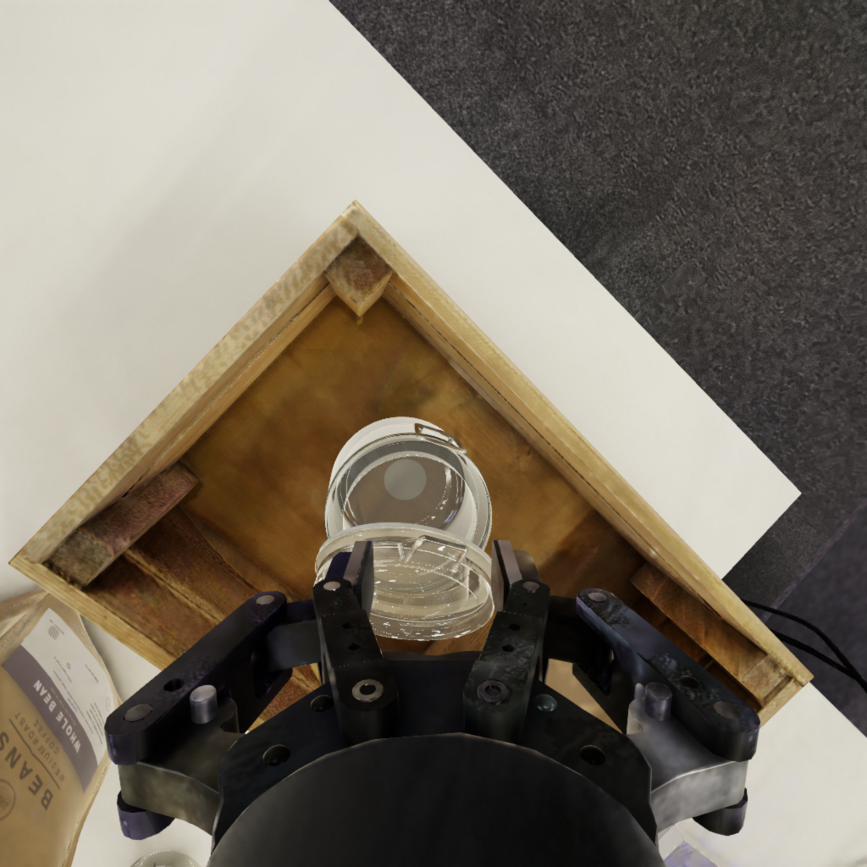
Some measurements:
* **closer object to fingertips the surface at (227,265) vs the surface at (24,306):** surface at (227,265)
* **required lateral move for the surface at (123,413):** left
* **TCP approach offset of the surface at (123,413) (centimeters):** 15.8
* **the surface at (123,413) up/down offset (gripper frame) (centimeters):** up: 3.0
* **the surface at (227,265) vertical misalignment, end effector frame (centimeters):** up: 12.7
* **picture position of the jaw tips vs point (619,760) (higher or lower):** higher
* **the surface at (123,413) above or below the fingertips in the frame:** above
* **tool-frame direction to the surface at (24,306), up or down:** up
